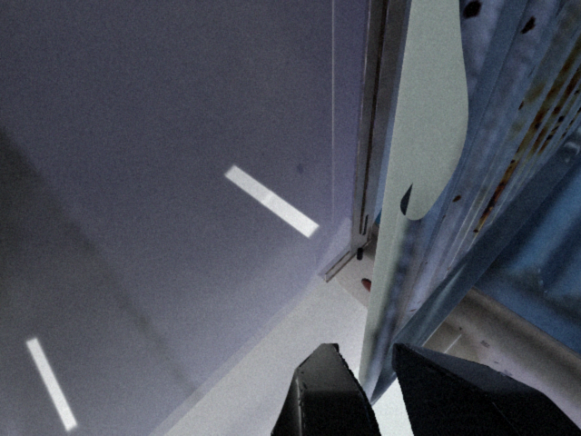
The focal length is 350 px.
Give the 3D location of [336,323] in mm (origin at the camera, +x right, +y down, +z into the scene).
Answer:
(46, 104, 341)

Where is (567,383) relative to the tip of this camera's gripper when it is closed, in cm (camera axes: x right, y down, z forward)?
(7.3, 2.5, 3.9)

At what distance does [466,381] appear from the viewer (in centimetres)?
4.6

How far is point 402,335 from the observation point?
102 millimetres

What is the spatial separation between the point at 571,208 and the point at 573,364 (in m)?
0.059

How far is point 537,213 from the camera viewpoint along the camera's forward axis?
0.139m

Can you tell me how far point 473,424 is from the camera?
0.137ft

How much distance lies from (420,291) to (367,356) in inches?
0.93

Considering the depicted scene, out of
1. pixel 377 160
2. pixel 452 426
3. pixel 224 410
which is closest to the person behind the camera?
pixel 452 426

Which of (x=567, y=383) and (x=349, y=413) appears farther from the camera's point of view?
(x=567, y=383)

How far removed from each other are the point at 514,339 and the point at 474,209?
7.9 centimetres

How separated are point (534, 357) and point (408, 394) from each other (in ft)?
0.269

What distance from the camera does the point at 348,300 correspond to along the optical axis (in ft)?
1.066

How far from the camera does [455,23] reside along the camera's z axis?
0.58 inches

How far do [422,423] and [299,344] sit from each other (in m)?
0.245

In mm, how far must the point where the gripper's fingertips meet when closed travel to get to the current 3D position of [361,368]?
7

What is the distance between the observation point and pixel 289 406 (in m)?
0.047

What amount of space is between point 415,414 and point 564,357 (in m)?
0.086

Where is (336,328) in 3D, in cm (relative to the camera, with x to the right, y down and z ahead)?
(4.7, 11.2, 35.0)

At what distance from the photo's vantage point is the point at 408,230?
0.70 inches

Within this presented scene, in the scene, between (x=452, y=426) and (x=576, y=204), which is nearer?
(x=452, y=426)

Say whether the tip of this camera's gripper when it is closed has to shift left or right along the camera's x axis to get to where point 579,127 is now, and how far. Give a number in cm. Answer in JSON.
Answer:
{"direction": "right", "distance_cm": 9.2}

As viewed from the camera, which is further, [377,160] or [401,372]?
[377,160]

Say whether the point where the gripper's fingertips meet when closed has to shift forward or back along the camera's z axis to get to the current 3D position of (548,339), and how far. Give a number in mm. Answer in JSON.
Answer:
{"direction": "forward", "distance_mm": 41}

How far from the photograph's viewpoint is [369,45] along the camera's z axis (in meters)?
0.076

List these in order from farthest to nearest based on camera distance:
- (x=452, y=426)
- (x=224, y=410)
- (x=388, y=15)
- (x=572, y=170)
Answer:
(x=224, y=410) > (x=572, y=170) > (x=388, y=15) > (x=452, y=426)

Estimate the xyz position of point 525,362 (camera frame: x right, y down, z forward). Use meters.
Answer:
(0.078, 0.048, 0.116)
